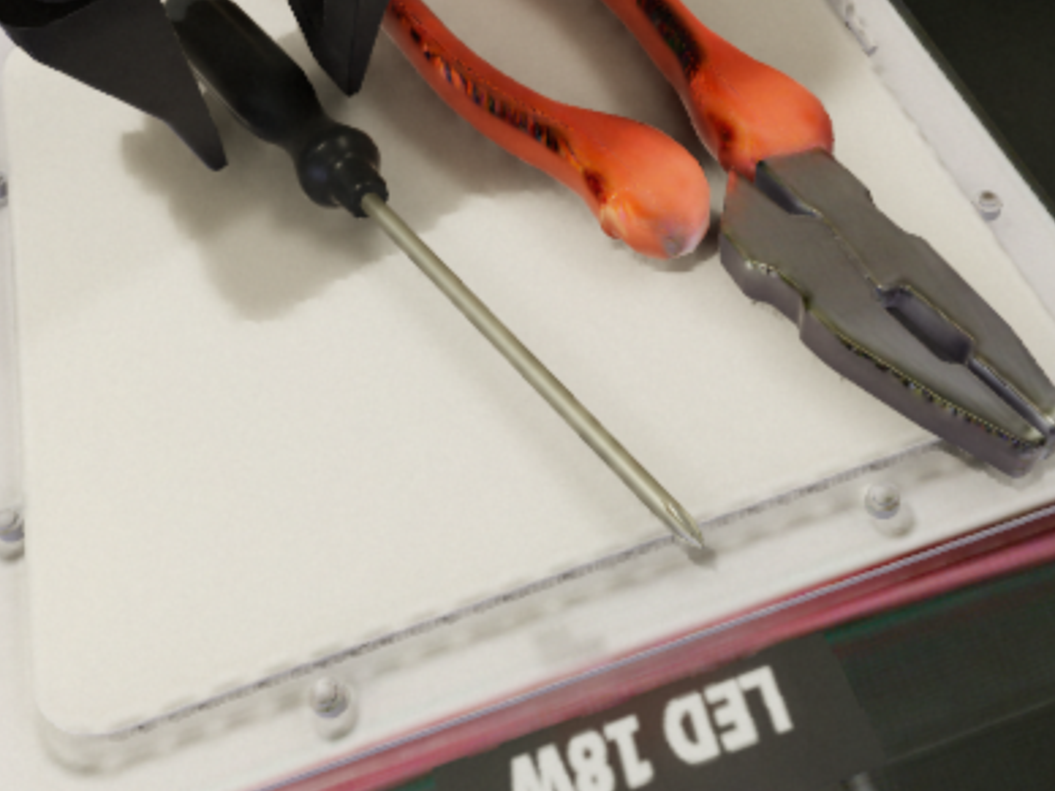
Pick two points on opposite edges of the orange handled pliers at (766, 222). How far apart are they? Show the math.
True span ≈ 2.9 cm
Opposite edges: (720, 261), (839, 161)
Span in pixels = √((839 − 720)² + (261 − 161)²) = 155 px
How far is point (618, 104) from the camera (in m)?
0.231
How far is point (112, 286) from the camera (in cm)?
21.4
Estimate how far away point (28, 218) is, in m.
0.225
